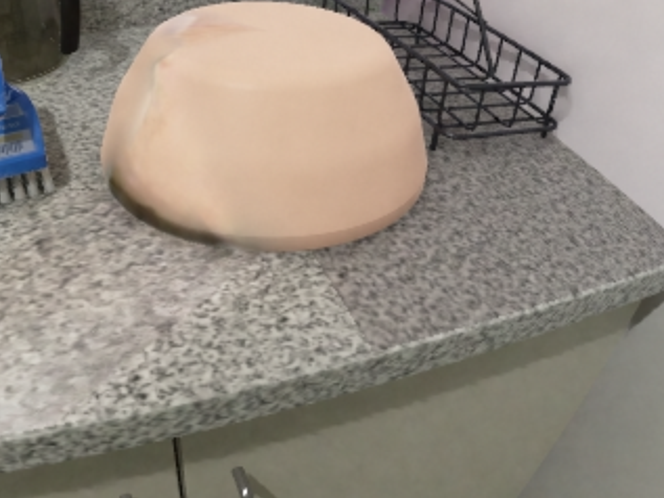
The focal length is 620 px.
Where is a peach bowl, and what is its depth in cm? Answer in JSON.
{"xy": [218, 124], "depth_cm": 38.4}
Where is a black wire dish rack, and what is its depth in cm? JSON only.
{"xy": [476, 3], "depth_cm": 48.9}
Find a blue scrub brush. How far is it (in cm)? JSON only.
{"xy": [17, 145], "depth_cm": 43.8}
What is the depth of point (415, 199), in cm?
46.1
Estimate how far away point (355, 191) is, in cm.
40.6
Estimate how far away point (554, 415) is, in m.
0.569
